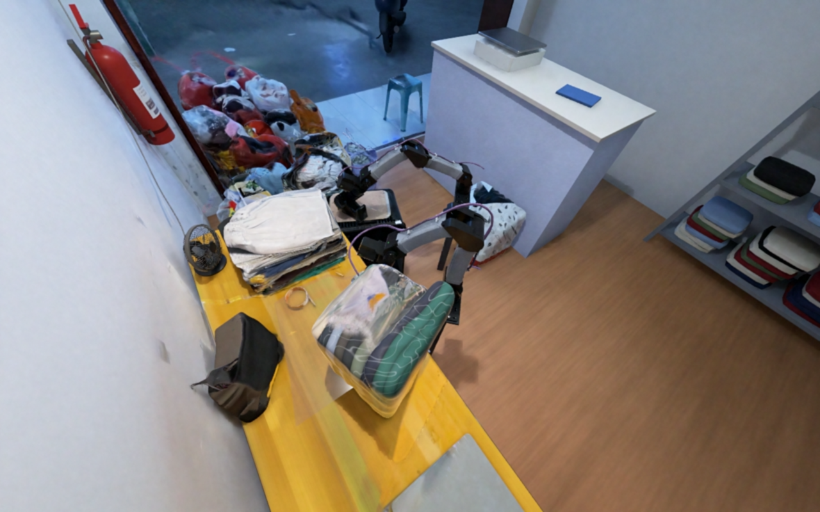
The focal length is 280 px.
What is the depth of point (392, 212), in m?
1.532
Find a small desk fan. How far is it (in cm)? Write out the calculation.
Pixel: (215, 262)
Edge pixels: (195, 224), (212, 275)
Size in pixels = sqrt((212 - 195)^2 + (275 - 224)^2) = 54 px
Real size ≈ 20.4 cm
Distance from the camera = focal length * real size / size in pixels = 280 * 20.4 / 54 = 105.8 cm
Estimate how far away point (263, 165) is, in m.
2.028
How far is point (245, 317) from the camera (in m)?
0.838
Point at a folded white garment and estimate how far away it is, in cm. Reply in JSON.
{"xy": [305, 217], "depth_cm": 100.2}
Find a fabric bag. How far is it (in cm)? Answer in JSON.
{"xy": [245, 395], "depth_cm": 74.9}
